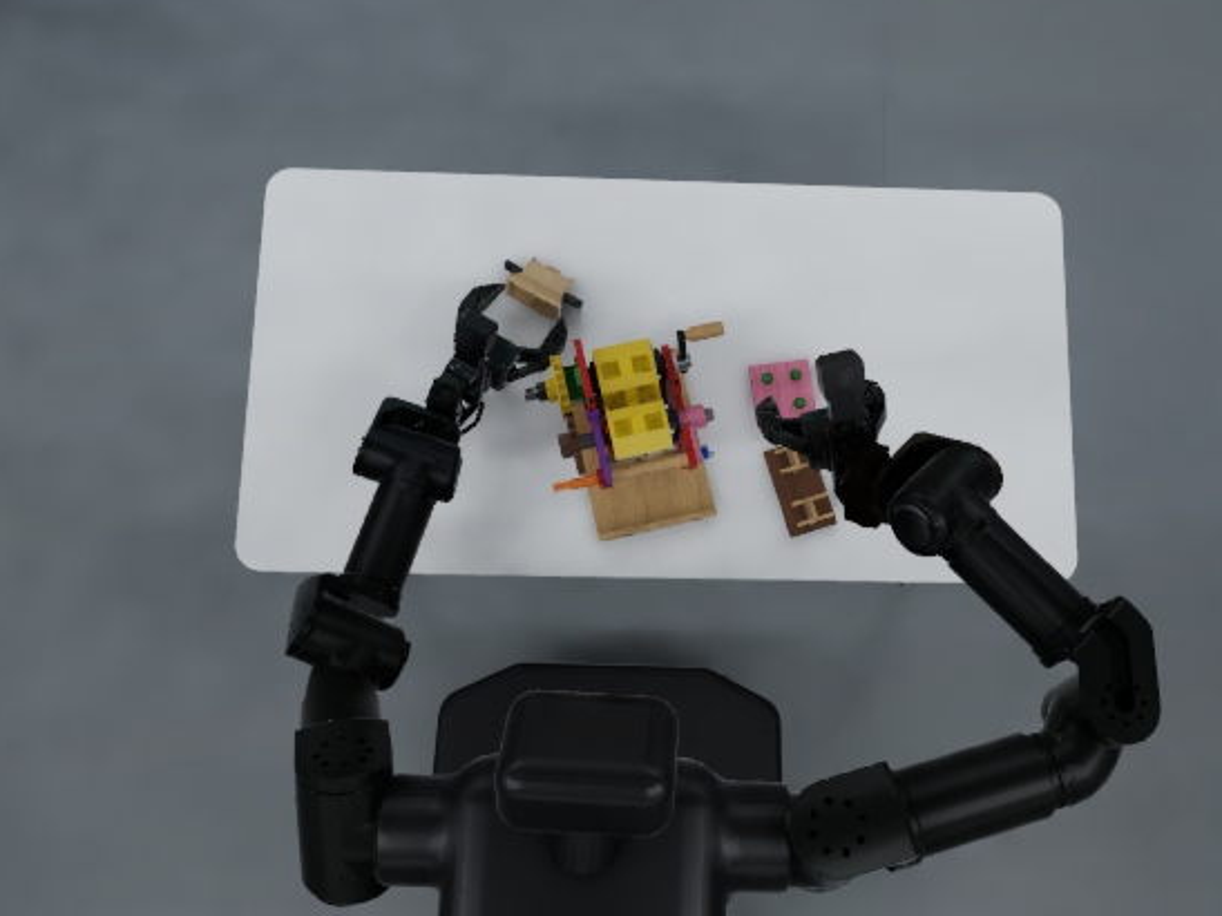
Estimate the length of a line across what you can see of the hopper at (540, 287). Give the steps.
Real size ≈ 12.7 cm
Edge pixels: (504, 267), (580, 309)
Apparent size = sqrt((580 - 504)^2 + (309 - 267)^2) = 87 px
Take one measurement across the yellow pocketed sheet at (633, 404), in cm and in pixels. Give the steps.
Real size ≈ 14.8 cm
Edge pixels: (620, 344), (644, 453)
Apparent size = sqrt((644 - 620)^2 + (453 - 344)^2) = 112 px
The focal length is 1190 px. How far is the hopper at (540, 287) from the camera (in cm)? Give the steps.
Depth = focal length * real size / apparent size = 1190 * 12.7 / 87 = 173.7 cm
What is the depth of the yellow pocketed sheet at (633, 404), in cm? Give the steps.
Depth = focal length * real size / apparent size = 1190 * 14.8 / 112 = 157.2 cm
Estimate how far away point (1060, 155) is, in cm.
269.9
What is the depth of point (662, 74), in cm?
268.9
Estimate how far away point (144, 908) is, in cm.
229.0
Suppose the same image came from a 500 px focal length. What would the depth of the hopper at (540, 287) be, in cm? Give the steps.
Depth = focal length * real size / apparent size = 500 * 12.7 / 87 = 73.0 cm
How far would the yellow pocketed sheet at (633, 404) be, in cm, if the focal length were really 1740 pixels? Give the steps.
Depth = focal length * real size / apparent size = 1740 * 14.8 / 112 = 229.9 cm
